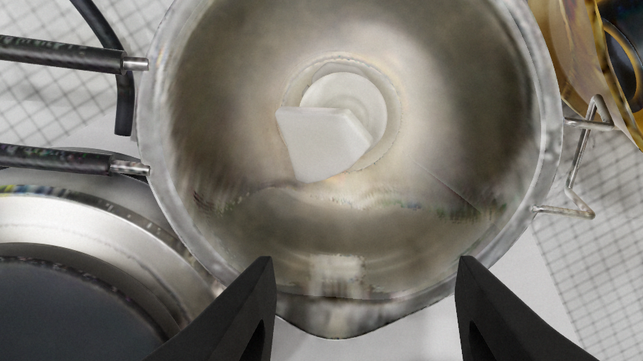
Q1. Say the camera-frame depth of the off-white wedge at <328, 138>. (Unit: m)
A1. Its depth is about 0.163 m.

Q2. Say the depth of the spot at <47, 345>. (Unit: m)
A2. Its depth is about 0.133 m.

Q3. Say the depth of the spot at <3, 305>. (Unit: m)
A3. Its depth is about 0.129 m.

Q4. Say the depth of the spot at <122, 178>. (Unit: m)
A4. Its depth is about 0.152 m.

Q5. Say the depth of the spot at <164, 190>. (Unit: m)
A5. Its depth is about 0.136 m.

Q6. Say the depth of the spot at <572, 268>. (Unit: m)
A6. Its depth is about 0.217 m.

